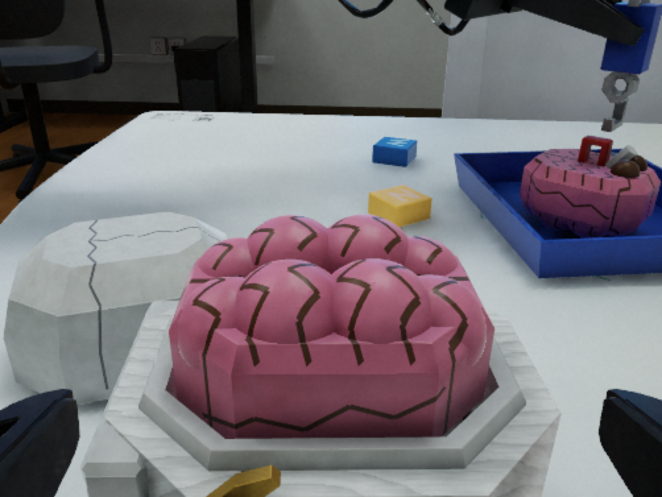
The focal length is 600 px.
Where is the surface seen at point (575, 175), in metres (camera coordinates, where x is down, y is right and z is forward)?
(-0.041, 0.138, 0.343)

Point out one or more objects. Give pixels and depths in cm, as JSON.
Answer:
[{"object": "yellow block", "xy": [401, 198], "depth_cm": 38.5}, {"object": "blue block", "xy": [402, 152], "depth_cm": 48.2}, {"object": "hanger", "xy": [636, 58], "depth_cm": 34.0}]

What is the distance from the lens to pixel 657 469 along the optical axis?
0.085 meters

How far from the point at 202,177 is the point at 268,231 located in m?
0.336

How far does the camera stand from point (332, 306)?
119 millimetres

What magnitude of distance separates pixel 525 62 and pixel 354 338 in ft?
1.994

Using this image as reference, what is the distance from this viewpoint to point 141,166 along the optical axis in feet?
1.586

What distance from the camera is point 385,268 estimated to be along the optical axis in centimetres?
12.2

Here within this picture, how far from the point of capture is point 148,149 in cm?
52.6

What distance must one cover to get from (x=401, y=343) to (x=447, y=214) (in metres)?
0.295

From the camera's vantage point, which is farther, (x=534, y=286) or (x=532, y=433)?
(x=534, y=286)

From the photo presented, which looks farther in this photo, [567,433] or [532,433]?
[567,433]

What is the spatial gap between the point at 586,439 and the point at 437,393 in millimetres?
129

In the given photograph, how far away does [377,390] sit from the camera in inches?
4.61

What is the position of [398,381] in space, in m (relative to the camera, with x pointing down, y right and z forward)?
(0.026, 0.013, 0.116)

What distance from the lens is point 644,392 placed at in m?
0.242

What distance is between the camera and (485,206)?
1.278ft

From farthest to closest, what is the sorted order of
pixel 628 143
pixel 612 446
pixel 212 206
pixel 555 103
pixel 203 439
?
pixel 555 103, pixel 628 143, pixel 212 206, pixel 203 439, pixel 612 446
